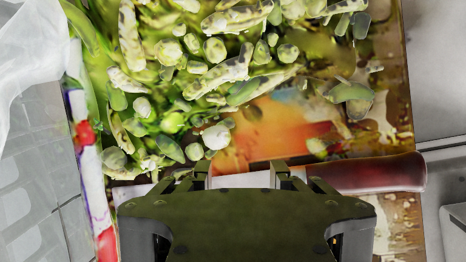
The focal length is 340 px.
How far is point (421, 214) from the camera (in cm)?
32.0
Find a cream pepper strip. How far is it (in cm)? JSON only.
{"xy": [118, 126], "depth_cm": 32.4}
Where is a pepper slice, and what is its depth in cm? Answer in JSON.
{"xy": [361, 105], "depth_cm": 30.4}
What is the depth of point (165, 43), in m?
0.27
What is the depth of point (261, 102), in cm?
32.4
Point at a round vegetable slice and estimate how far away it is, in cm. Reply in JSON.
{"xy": [216, 134], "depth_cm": 31.7}
